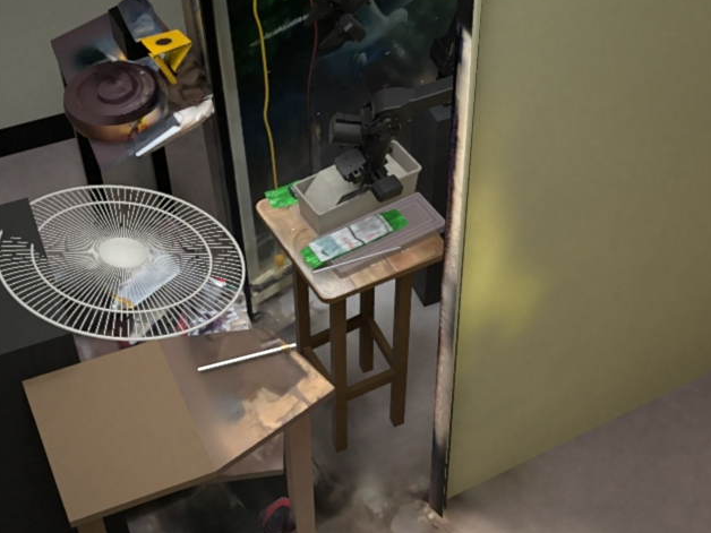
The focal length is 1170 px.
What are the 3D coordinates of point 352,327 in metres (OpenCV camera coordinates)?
(-0.007, 0.161, 3.086)

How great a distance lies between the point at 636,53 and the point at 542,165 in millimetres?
262

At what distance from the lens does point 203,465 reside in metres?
2.07

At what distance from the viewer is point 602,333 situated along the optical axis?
9.115 ft

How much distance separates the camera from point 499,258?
2.33 metres

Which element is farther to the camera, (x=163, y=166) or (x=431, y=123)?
(x=163, y=166)

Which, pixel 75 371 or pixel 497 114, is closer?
pixel 497 114

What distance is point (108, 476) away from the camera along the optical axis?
2.05 metres

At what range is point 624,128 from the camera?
2228 mm

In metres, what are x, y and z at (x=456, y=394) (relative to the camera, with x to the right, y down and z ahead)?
(0.227, 0.287, 2.635)

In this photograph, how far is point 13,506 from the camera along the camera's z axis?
2.47 m

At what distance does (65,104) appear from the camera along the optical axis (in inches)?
101.26

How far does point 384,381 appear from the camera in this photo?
9.739 ft

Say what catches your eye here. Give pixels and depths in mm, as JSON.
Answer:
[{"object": "translucent plastic lid", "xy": [414, 213], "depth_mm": 2637}, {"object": "dark brown round cylinder", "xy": [121, 105], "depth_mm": 2573}, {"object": "grey plastic box", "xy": [342, 217], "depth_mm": 2605}, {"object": "white printed packet", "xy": [331, 241], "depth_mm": 2563}, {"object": "crumpled white packaging", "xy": [165, 131], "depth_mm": 2590}, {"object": "thin silver rod", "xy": [246, 358], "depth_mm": 2212}]

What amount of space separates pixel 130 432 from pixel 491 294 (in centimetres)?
78.5

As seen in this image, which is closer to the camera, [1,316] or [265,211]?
[1,316]

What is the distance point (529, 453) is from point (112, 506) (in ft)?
4.44

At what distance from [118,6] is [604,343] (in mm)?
1385
